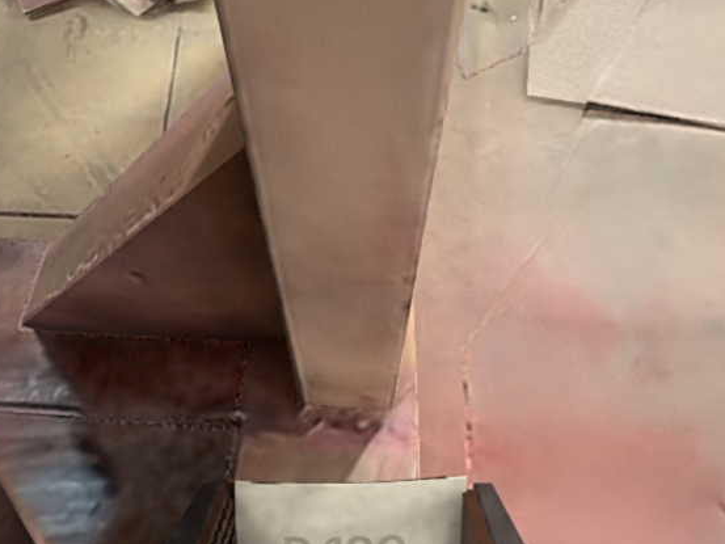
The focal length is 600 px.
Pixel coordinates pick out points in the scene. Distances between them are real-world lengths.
- d(the spot at [612, 80], the spot at [494, 542]): 26 centimeters.
- larger camera distance the spot at [3, 278] or the spot at [538, 16]: The spot at [538, 16].
- depth to the spot at [97, 480]: 17 centimeters.
- nearer of the spot at [612, 80] and the spot at [494, 542]: The spot at [494, 542].
- the spot at [396, 361] vs the spot at [181, 466] nearer camera: The spot at [396, 361].
